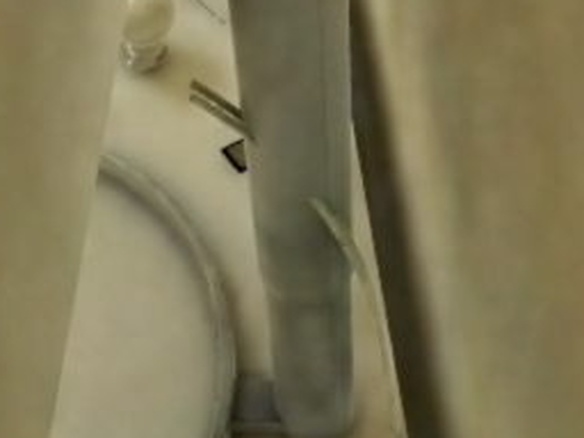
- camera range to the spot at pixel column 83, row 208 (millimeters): 591
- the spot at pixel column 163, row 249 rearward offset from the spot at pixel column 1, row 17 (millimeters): 447
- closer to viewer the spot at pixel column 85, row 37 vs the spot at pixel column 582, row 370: spot at pixel column 582, row 370
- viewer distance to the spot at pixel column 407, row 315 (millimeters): 959
